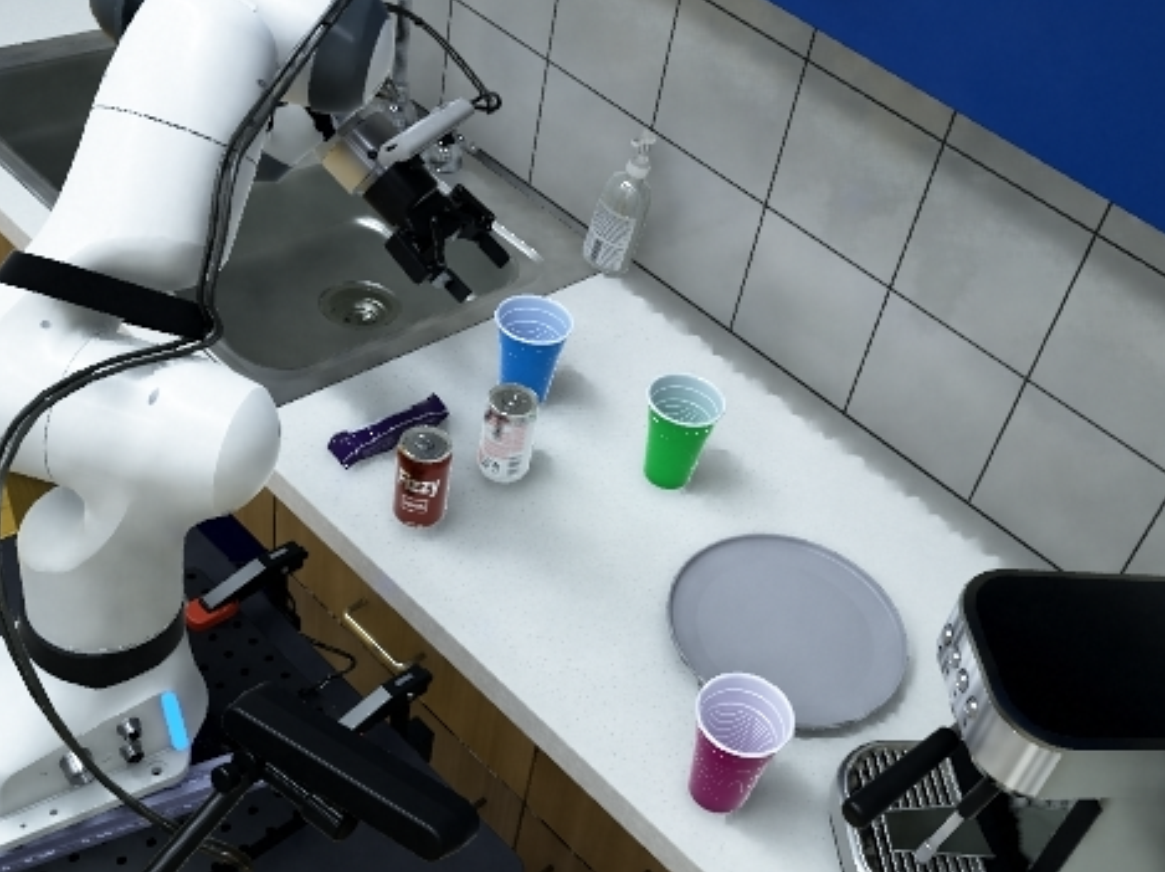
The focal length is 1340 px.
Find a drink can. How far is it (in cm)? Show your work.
Pixel: (416, 458)
Edges: (417, 529), (427, 425)
Apparent size = sqrt((427 - 417)**2 + (529 - 425)**2) = 104 px
Actual size ~ 11.1 cm
Depth = focal length * actual size / apparent size = 1340 * 11.1 / 104 = 143.0 cm
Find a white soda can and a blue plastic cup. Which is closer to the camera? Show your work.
White soda can: at (500, 411), depth ~ 143.1 cm
Blue plastic cup: at (540, 319), depth ~ 159.6 cm
Compare the depths: 143.1 < 159.6
Answer: white soda can
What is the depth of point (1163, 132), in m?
0.938
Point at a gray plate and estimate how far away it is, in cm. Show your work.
Pixel: (803, 597)
Edges: (676, 575), (901, 678)
Apparent size = sqrt((901 - 676)**2 + (678 - 575)**2) = 247 px
Actual size ~ 26.3 cm
Depth = focal length * actual size / apparent size = 1340 * 26.3 / 247 = 142.7 cm
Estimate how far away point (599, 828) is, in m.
1.349
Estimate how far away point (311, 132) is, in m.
1.379
